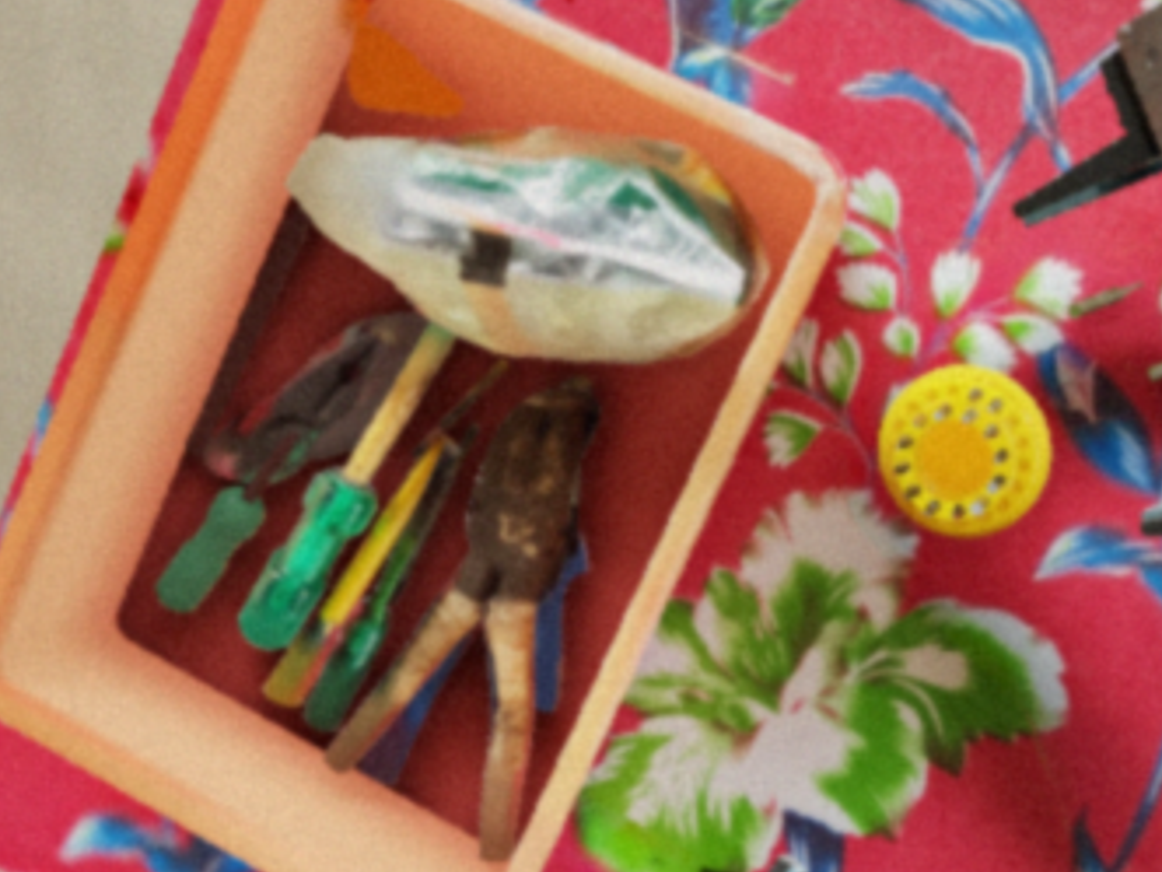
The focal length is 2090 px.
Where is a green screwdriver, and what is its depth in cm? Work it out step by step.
Position in the image: (344, 660)
Edge pixels: (315, 727), (456, 445)
Size in pixels = √((456 − 315)² + (727 − 445)²) = 315 px
True size ≈ 11.2 cm
Depth = focal length × true size ÷ size in pixels = 2090 × 11.2 ÷ 315 = 74.3 cm
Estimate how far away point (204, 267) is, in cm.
69.1
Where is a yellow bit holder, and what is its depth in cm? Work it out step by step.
Position in the image: (946, 453)
Edge pixels: (903, 389), (1025, 511)
Size in pixels = √((1025 − 903)² + (511 − 389)²) = 173 px
True size ≈ 5.5 cm
Depth = focal length × true size ÷ size in pixels = 2090 × 5.5 ÷ 173 = 66.4 cm
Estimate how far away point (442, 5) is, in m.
0.695
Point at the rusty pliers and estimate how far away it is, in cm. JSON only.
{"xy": [491, 579], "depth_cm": 69.2}
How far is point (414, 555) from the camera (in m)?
0.712
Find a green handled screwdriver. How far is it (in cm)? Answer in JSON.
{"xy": [288, 604], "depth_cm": 70.7}
